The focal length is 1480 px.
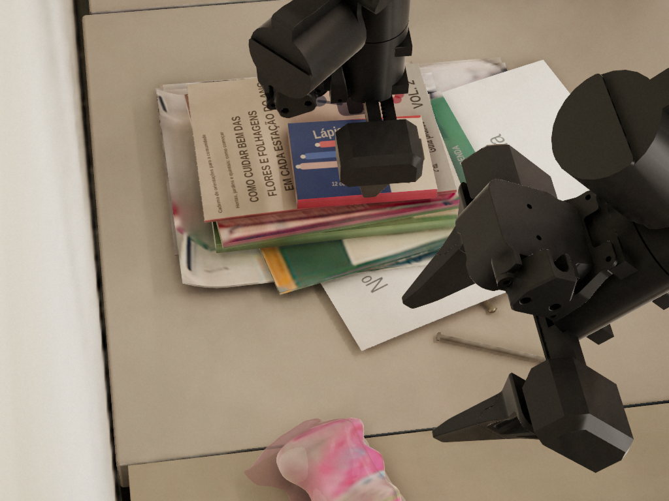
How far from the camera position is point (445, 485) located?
1.093 meters

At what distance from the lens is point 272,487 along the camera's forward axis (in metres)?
1.085

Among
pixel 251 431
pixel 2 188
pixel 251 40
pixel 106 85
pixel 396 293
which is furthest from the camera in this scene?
pixel 106 85

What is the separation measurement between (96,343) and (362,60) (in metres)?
0.282

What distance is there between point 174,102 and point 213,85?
4.2cm

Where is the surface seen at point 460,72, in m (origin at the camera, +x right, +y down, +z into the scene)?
(0.115, -0.163, 1.346)

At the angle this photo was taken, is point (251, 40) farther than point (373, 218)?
No

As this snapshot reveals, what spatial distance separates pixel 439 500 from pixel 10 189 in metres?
0.700

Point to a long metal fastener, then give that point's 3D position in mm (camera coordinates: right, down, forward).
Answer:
(459,340), at (99, 71, 1165)

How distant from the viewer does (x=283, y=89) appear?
40.71 inches

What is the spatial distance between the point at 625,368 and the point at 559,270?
1.560 feet

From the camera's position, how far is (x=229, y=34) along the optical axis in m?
1.365

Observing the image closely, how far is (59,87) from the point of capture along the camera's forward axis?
0.883 metres

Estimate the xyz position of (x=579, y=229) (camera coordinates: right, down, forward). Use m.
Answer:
(0.125, -0.011, 0.755)

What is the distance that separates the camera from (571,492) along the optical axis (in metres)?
1.093

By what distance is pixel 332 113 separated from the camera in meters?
1.260

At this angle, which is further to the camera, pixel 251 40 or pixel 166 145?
pixel 166 145

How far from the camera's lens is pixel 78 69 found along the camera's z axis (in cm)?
134.3
